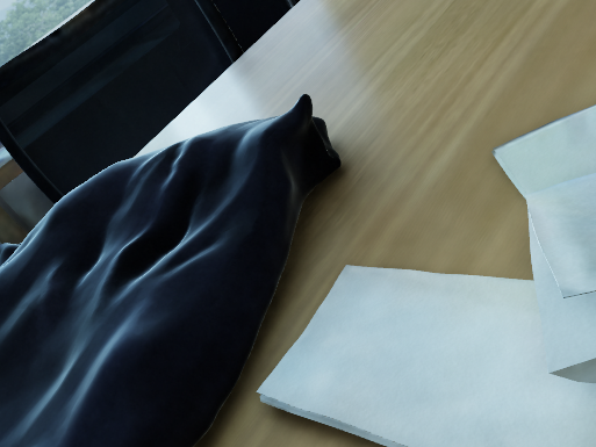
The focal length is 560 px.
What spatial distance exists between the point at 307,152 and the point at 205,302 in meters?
0.166

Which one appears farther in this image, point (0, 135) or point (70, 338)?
point (0, 135)

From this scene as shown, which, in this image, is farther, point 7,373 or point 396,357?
point 7,373

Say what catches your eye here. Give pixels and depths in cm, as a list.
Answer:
- dark blue cloth [85, 308]: 39.8 cm

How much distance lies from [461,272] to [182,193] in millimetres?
225

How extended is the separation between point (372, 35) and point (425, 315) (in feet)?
1.531

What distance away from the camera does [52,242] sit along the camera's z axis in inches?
18.74

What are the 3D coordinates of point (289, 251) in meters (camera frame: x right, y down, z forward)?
(-0.008, 0.021, 0.426)

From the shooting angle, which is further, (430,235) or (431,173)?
(431,173)

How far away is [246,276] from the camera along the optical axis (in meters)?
0.365

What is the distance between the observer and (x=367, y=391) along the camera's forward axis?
285 mm

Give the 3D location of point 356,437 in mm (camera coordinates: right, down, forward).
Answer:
(26, 104, 280)

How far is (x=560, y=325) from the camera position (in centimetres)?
23.7

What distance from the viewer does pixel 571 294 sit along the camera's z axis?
209 mm

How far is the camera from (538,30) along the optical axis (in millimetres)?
502

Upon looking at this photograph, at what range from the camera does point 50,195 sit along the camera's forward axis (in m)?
0.943

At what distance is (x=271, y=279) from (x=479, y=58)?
0.284m

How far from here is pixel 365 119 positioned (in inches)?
20.95
